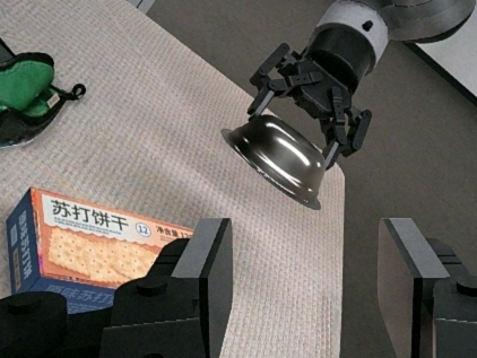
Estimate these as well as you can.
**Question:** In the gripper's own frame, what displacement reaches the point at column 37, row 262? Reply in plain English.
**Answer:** In the end effector's own frame, reaching the point at column 37, row 262 takes a move of 8.0 inches to the left, 5.2 inches down and 13.0 inches forward.

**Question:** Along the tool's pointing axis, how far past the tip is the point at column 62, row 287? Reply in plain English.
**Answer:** Along the tool axis, the point at column 62, row 287 sits beyond the tool tip by 13.2 inches.

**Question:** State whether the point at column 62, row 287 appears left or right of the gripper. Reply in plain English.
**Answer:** The side of the gripper that the point at column 62, row 287 is on is the left.

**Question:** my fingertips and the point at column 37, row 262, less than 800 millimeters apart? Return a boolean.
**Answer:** True

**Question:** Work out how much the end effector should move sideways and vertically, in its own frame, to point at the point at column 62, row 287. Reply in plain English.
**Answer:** To center the point at column 62, row 287 on the tool axis, the gripper moves 7.4 inches to the left and 6.1 inches down.

